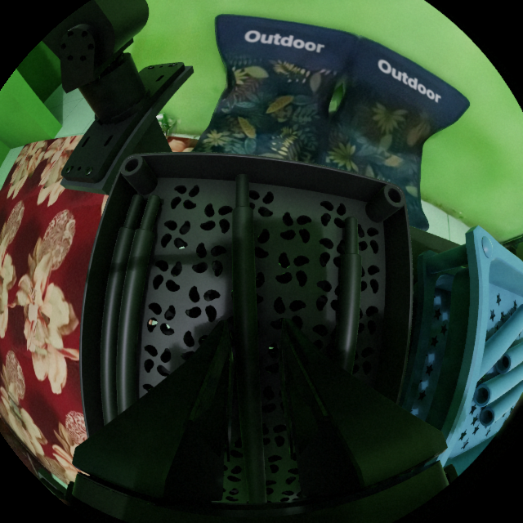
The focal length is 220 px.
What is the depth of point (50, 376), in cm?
50.9
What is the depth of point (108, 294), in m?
0.097
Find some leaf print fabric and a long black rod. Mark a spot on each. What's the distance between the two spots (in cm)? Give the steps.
Leaf print fabric: at (290, 82), depth ~ 43.3 cm
Long black rod: at (241, 239), depth ~ 10.6 cm
Gap across the image ~ 47.4 cm
Depth gap = 43.3 - 10.6 = 32.7 cm
Distance = sqrt(gap across the image**2 + depth gap**2) = sqrt(47.4**2 + 32.7**2) = 57.6 cm
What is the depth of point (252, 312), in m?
0.100
